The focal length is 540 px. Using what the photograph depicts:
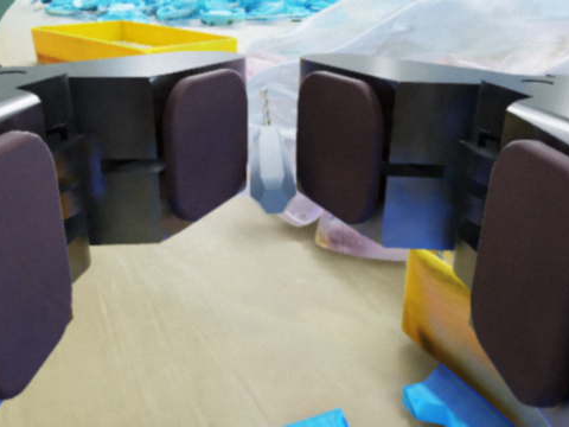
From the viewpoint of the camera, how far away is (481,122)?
0.09m

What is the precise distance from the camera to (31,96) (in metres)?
0.07

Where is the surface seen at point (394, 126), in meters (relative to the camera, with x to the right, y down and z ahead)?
(0.020, -0.016, 0.100)

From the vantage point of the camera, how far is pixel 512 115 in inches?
2.80

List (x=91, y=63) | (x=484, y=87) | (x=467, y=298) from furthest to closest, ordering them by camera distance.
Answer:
(x=467, y=298) → (x=91, y=63) → (x=484, y=87)

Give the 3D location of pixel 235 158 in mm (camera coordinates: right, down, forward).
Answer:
(-12, -13, 126)

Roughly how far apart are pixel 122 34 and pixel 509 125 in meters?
0.83

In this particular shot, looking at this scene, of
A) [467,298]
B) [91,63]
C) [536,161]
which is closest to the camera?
[536,161]

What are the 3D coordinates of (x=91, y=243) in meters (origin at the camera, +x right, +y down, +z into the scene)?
(-0.038, 0.006, 0.107)

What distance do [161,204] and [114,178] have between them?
1.0 centimetres

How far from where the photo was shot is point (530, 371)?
0.207ft

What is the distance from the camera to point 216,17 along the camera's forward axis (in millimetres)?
1086

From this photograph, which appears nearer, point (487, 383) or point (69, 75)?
point (69, 75)

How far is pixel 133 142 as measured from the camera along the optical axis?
0.10 meters

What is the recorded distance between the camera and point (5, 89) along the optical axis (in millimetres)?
74

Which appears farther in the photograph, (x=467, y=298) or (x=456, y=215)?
(x=467, y=298)

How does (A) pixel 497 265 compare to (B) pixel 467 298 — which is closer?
(A) pixel 497 265

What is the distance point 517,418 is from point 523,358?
116 millimetres

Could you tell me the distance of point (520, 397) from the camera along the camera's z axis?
0.07 metres

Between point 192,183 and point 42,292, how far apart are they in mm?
46

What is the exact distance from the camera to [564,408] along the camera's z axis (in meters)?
0.06
